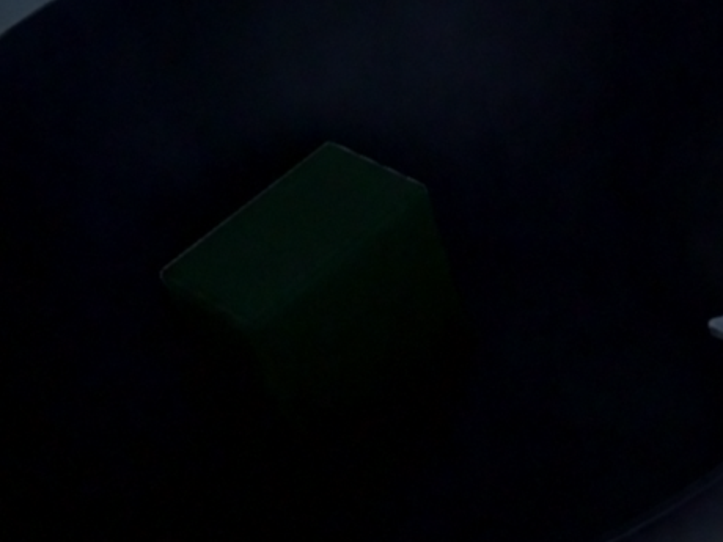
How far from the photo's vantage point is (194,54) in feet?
0.96

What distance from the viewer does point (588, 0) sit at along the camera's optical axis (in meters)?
0.28

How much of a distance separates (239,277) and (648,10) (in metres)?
0.09

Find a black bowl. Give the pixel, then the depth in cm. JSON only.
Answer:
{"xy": [607, 470], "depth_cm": 24.5}

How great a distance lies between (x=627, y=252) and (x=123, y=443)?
98 mm

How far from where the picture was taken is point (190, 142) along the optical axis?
0.974 feet

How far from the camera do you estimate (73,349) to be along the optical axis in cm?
27.8

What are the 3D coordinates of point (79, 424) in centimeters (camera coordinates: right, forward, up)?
(-4.9, 27.0, -2.7)

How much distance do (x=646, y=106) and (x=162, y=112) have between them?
0.09 m

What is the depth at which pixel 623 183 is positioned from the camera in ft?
0.93

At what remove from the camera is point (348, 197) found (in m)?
0.26

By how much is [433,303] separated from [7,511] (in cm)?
7.8

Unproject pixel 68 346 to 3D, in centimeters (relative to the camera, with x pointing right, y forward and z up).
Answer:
(-5.2, 27.8, -1.4)

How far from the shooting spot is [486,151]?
29.8 cm

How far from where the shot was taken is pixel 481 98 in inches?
11.71

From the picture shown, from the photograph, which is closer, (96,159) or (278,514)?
(278,514)

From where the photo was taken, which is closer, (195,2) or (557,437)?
(557,437)
